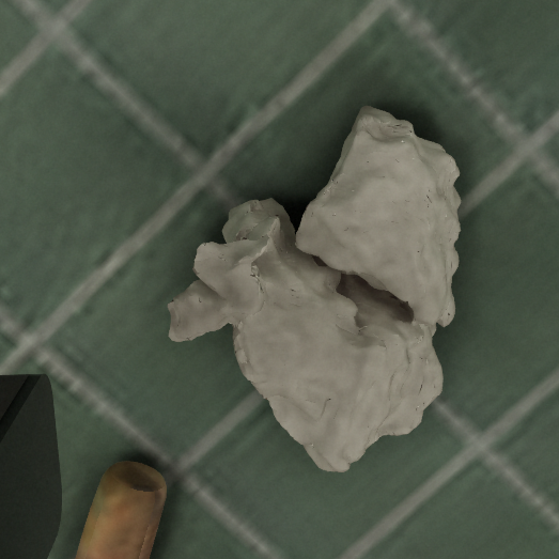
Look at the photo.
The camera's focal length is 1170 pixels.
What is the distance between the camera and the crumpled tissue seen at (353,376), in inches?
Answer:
approximately 8 in
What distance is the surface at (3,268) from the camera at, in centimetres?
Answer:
approximately 23 cm
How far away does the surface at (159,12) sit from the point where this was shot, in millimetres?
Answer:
approximately 211 mm
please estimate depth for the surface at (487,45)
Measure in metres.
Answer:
approximately 0.21 m
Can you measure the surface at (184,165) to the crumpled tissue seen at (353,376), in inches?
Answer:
approximately 2 in
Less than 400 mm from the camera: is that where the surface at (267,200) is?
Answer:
yep
